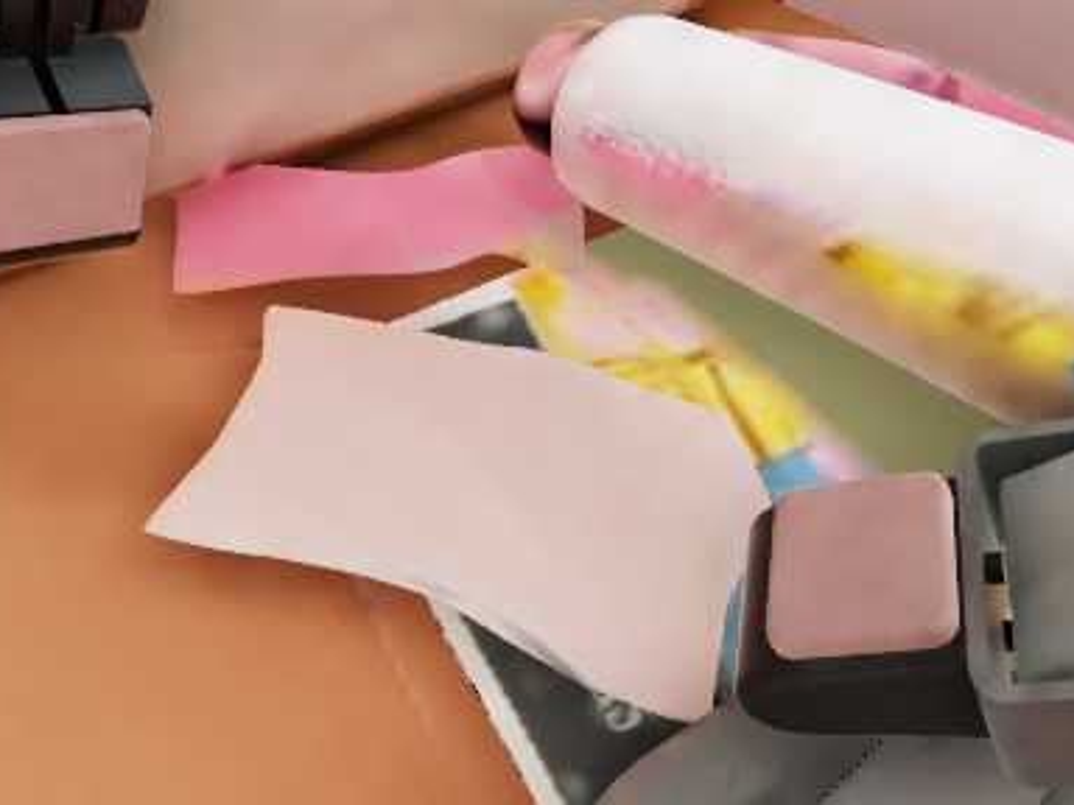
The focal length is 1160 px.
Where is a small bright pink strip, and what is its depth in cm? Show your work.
Position in the image: (510, 208)
Edge pixels: (179, 227), (581, 209)
Size in pixels = sqrt((581 - 179)^2 + (227 - 209)^2) = 402 px
Actual size ≈ 7.1 cm
Distance = focal length * actual size / size in pixels = 1160 * 7.1 / 402 = 20.5 cm
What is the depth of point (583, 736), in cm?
15.8
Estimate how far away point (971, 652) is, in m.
0.118
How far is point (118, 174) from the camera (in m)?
0.162
